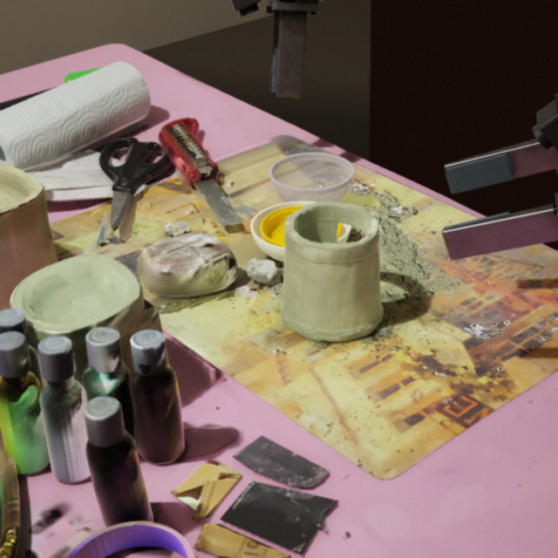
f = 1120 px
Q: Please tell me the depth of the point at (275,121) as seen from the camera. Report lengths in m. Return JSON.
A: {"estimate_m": 1.162}
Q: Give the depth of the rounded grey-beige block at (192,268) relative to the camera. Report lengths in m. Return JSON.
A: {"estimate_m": 0.854}
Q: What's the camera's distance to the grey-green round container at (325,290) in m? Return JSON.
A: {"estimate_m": 0.795}
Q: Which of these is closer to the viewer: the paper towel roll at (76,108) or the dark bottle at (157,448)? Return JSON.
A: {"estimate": "dark bottle"}
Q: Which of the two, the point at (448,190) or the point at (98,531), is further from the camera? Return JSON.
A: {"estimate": "point at (448,190)"}
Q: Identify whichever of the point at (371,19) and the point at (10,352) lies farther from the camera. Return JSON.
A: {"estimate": "point at (371,19)"}
